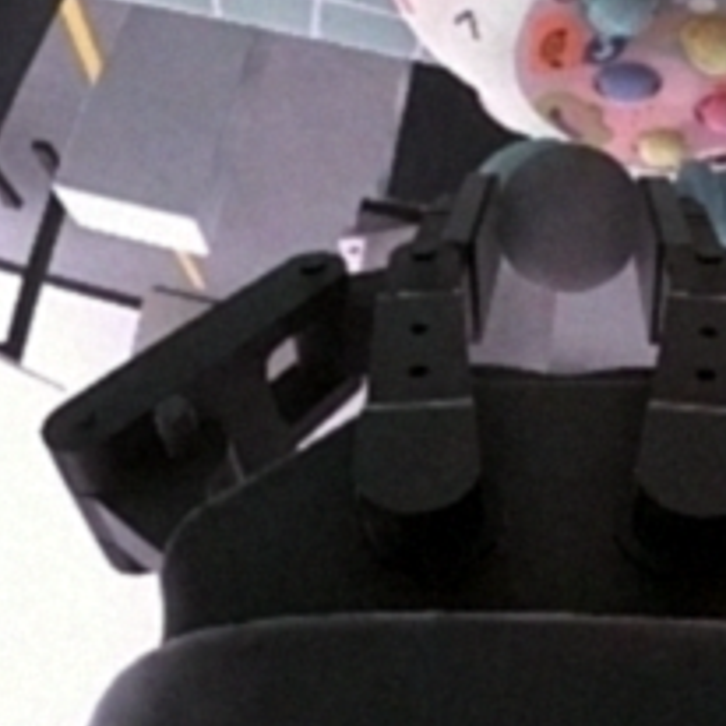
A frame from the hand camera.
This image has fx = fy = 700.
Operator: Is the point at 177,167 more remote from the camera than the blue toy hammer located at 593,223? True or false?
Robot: true
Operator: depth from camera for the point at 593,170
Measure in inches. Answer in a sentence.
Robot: Along the camera's viewing axis, the point at 593,170 is 5.4 inches out.
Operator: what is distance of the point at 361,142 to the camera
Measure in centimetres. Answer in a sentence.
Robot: In this image, the depth of the point at 361,142 is roughly 175.8 centimetres.
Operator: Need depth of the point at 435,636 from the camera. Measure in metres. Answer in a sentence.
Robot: The camera is separated from the point at 435,636 by 0.032 metres.
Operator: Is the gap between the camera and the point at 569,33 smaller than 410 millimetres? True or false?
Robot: true
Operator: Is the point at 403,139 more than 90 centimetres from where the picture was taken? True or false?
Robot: false
